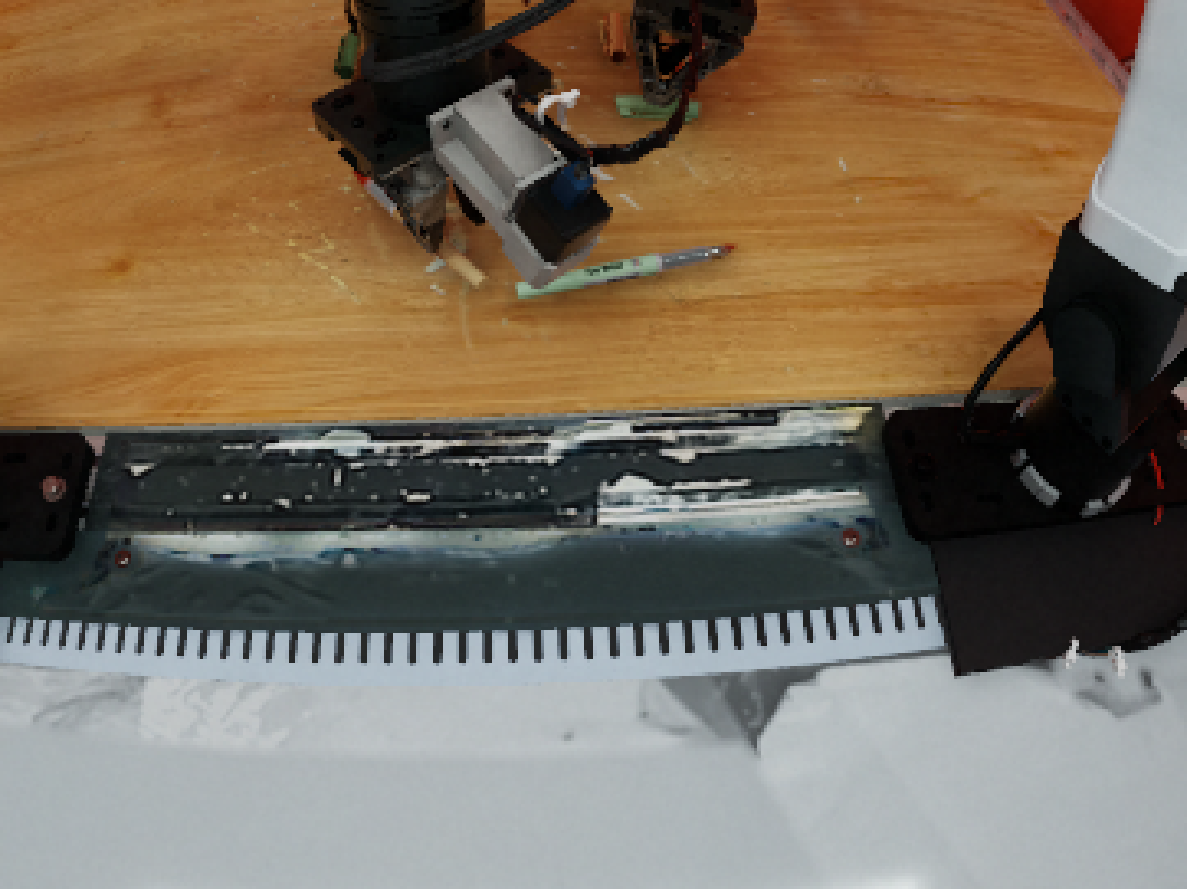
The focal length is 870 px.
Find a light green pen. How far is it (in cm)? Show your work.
Location: (654, 267)
Endpoints: (515, 290), (734, 248)
Apparent size = √((734 - 515)² + (290 - 248)²) = 223 px
True size ≈ 12.6 cm
Depth = focal length · true size / apparent size = 870 · 12.6 / 223 = 49.2 cm
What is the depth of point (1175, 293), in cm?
26.8
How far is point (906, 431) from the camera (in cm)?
40.6
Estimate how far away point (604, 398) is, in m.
0.432
